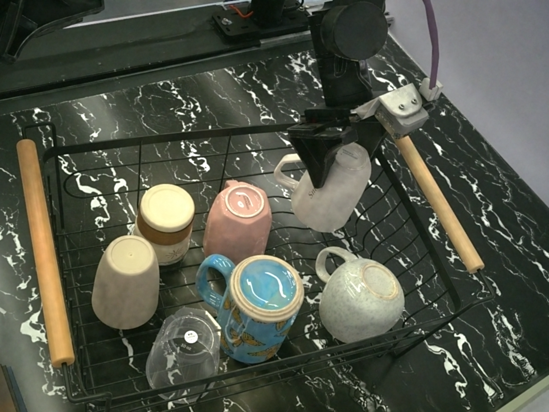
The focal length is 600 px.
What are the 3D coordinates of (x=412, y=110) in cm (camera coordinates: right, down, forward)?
(14.4, -10.0, 62.5)

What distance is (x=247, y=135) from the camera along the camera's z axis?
987 millimetres

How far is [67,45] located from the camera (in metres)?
1.006

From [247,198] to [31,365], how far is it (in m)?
0.315

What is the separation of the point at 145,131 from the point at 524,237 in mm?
644

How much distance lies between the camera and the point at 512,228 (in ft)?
3.293

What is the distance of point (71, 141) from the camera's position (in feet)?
2.933

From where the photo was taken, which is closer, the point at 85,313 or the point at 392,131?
the point at 392,131

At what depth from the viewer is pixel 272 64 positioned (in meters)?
1.112

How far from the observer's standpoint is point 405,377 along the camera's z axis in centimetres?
79.1

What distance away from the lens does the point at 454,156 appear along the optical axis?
107.8 centimetres

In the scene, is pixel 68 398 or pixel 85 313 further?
pixel 85 313

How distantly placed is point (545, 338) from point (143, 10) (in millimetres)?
883

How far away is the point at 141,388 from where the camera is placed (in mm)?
702

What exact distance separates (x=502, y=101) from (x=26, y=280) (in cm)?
88.3

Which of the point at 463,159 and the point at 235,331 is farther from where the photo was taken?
the point at 463,159

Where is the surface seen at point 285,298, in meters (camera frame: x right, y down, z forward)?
(0.013, 0.101, 0.659)

